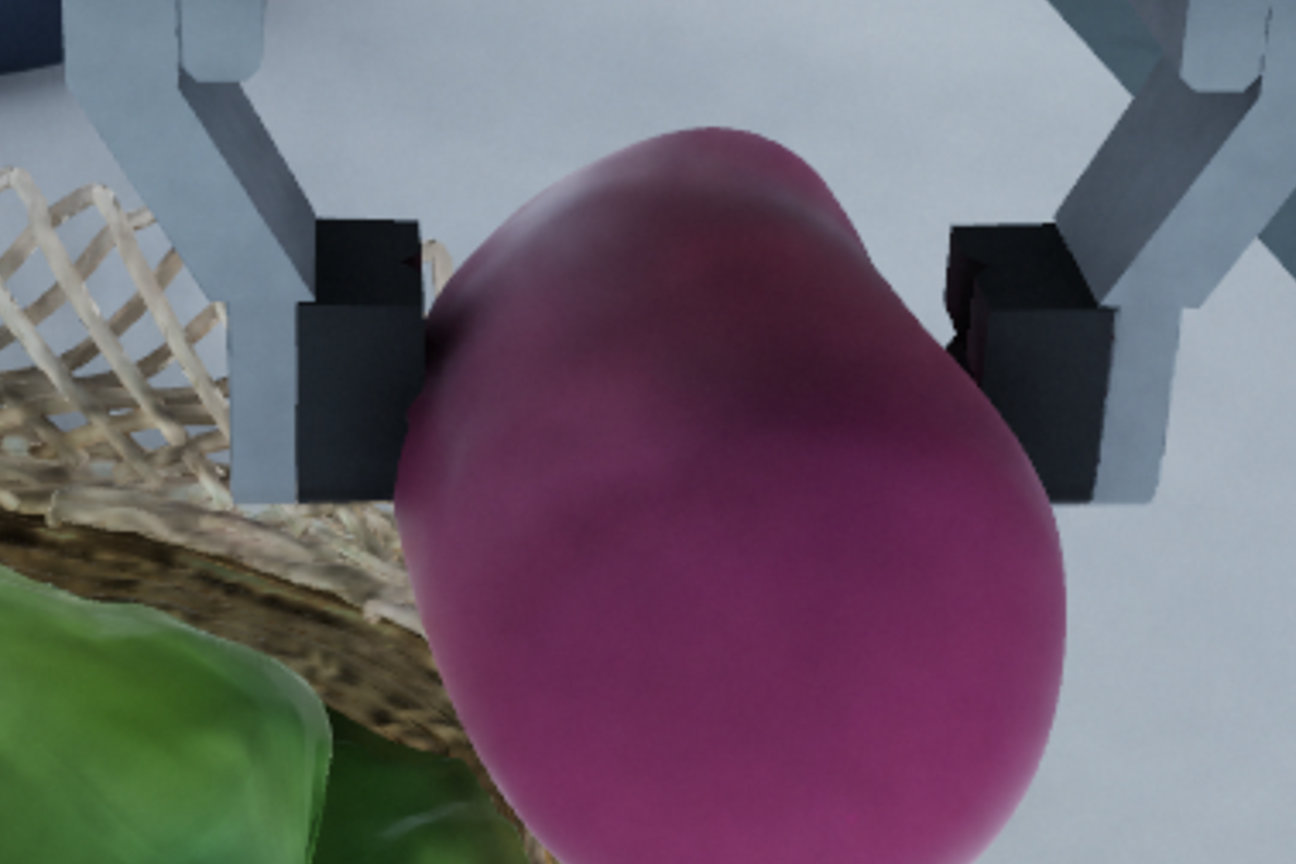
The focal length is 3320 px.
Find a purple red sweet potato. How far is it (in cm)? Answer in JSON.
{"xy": [804, 745], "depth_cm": 20.9}
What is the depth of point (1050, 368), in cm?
24.7
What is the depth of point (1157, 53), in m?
2.172
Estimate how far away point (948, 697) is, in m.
0.211
